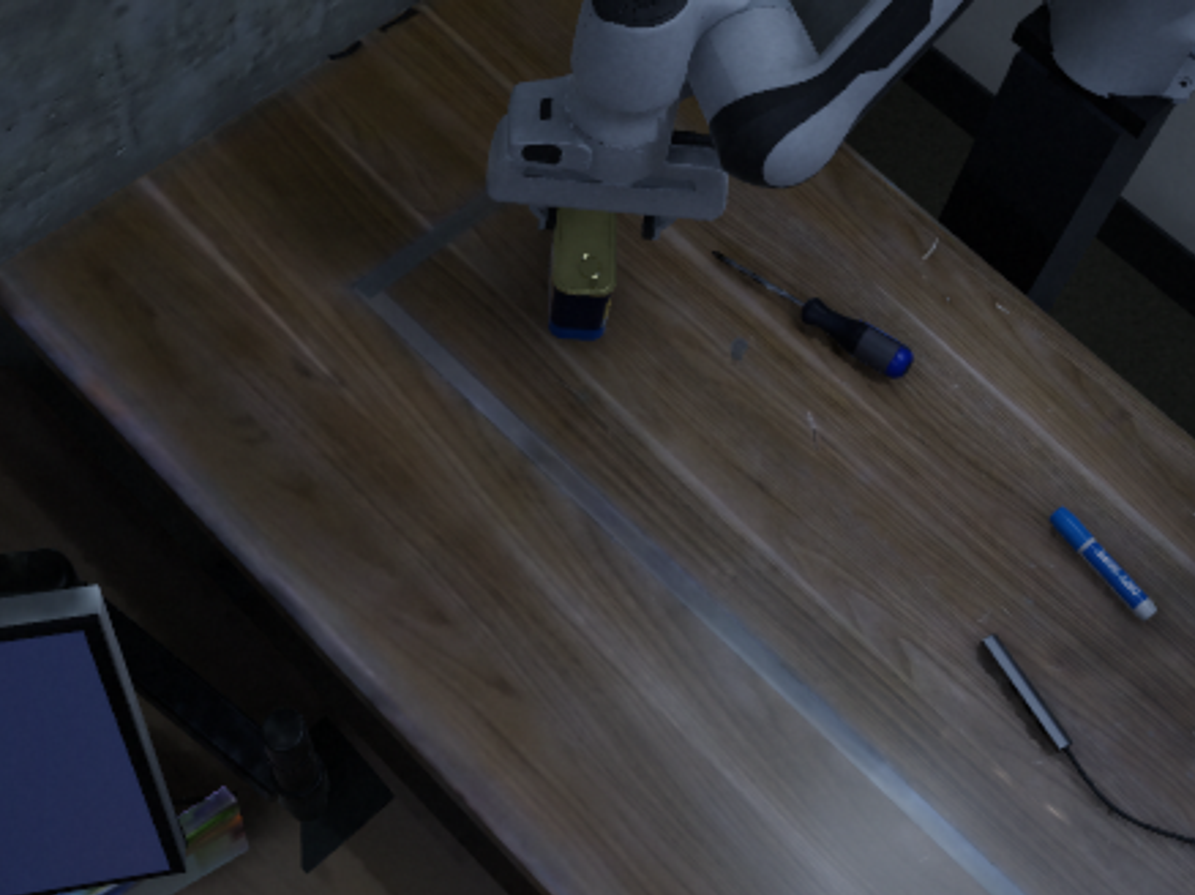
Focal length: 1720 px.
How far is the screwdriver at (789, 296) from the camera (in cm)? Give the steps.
Actual size ≈ 21.5 cm
Edge pixels: (713, 251), (908, 368)
Size in the image = √((908 − 713)² + (368 − 251)²) = 227 px
Depth = focal length × actual size ÷ size in the image = 1720 × 21.5 ÷ 227 = 162.9 cm
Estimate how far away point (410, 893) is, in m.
1.452
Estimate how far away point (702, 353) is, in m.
1.575
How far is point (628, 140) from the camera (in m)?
1.321
